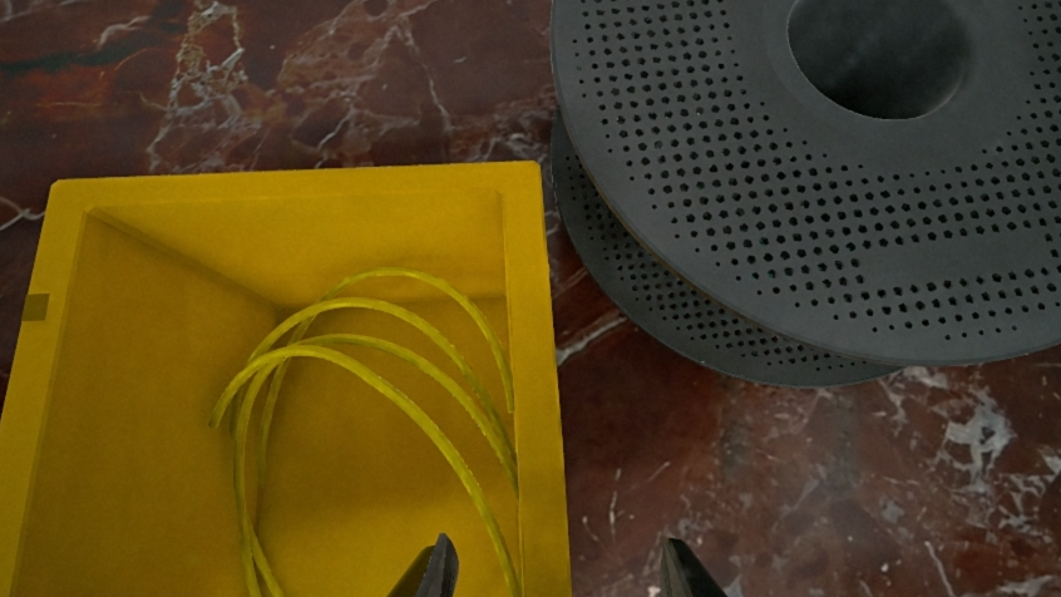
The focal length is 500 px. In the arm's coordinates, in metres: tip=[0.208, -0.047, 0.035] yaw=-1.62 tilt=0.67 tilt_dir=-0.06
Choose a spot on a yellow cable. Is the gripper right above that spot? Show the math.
Yellow cable: pixel (271, 358)
Spot straight below the gripper: (554, 563)
Offset right in the picture ≈ -0.077 m
Offset up in the picture ≈ 0.048 m
Picture right, in the arm's axes = (cos(yaw), sin(yaw)) = (cos(-1.62), sin(-1.62)) = (-0.049, -0.999)
Picture up, in the arm's axes = (-sin(yaw), cos(yaw)) = (0.999, -0.049)
Move = offset right · picture right + offset up · picture up = -0.077 · (-0.049, -0.999) + 0.048 · (0.999, -0.049) = (0.052, 0.075) m
New position = tip + move = (0.208, -0.047) + (0.052, 0.075) = (0.260, 0.028) m
Distance to move = √(0.052² + 0.075²) = 0.091 m
Lined up (within 0.02 m)? 0.091 ≥ 0.02, so no
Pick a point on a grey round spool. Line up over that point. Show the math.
Grey round spool: pixel (995, 123)
Spot straight below the gripper: (554, 563)
Offset right in the picture ≈ 0.130 m
Offset up in the picture ≈ 0.111 m
Picture right, in the arm's axes = (cos(yaw), sin(yaw)) = (cos(-1.62), sin(-1.62)) = (-0.049, -0.999)
Picture up, in the arm's axes = (-sin(yaw), cos(yaw)) = (0.999, -0.049)
Move = offset right · picture right + offset up · picture up = 0.130 · (-0.049, -0.999) + 0.111 · (0.999, -0.049) = (0.105, -0.135) m
New position = tip + move = (0.208, -0.047) + (0.105, -0.135) = (0.313, -0.182) m
Distance to move = √(0.105² + (-0.135)²) = 0.171 m
Already lined up (within 0.02 m)? 0.171 ≥ 0.02, so no
